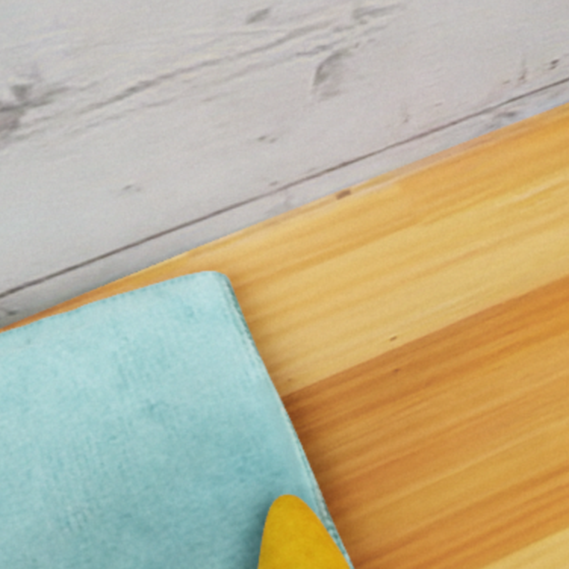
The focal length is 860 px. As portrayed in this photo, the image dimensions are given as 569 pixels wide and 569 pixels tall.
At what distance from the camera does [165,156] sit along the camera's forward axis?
20.9 centimetres

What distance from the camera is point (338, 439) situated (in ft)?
0.714

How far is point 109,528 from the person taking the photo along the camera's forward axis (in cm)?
19.7

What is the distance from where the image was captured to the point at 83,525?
0.196 metres

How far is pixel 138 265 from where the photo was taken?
23.9cm

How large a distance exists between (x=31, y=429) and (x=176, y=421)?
0.035 metres

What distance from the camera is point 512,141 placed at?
26.0 centimetres

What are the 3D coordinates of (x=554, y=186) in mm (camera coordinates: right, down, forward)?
(79, -28, 252)

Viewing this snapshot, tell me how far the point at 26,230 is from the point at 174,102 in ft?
0.159

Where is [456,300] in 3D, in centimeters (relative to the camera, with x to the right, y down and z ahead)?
(4.7, 0.5, 23.6)

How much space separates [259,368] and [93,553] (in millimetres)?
59

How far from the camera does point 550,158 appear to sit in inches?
10.13

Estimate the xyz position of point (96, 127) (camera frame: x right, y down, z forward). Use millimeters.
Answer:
(-41, -34, 192)

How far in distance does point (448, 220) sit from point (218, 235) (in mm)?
66

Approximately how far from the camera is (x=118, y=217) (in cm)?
22.0

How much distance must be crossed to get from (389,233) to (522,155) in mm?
49

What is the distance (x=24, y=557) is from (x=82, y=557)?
0.042ft

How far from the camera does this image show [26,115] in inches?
7.11
